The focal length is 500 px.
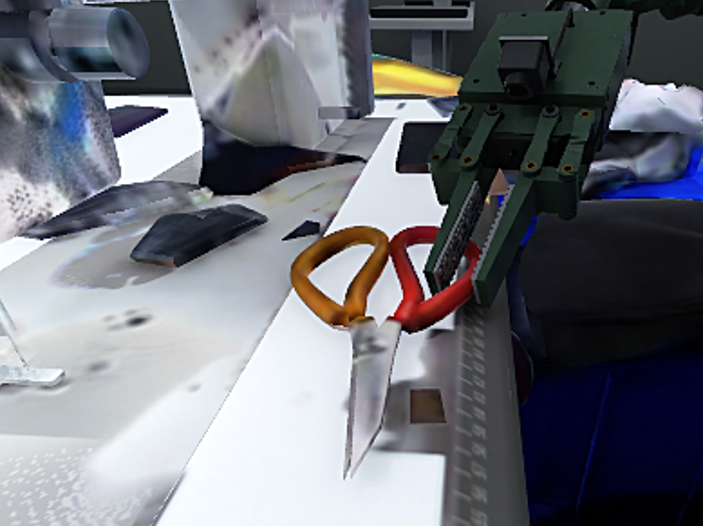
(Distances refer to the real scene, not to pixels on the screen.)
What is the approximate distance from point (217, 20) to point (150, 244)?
212mm

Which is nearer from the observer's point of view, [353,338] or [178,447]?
[178,447]

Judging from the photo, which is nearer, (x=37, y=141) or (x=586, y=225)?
(x=37, y=141)

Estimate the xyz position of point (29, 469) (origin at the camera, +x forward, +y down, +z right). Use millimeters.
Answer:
(191, 73, -110)

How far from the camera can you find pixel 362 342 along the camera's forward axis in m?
0.220

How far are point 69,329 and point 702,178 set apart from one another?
1.163 meters

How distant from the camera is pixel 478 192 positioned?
11.20 inches

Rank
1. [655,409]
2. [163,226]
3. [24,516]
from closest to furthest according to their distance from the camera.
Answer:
1. [24,516]
2. [163,226]
3. [655,409]

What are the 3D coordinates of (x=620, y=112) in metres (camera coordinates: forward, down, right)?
(1.001, -0.310, 0.562)

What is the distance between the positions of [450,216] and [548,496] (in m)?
0.555

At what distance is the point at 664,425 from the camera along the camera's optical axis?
1.823ft

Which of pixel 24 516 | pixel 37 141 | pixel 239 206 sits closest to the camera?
pixel 24 516

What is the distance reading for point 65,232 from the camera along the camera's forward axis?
0.381 m

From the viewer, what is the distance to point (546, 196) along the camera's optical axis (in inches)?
10.64

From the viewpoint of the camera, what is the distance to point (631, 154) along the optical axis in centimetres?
98.8

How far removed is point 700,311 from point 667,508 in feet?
1.068

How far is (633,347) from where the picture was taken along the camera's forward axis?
523 mm

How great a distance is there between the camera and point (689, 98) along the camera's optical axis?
971mm

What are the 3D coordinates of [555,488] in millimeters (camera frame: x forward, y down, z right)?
(629, 314, 285)

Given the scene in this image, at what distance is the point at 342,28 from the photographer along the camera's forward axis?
62.4 cm

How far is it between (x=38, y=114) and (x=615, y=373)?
1.824 ft

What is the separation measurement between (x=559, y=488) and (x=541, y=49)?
0.585 metres
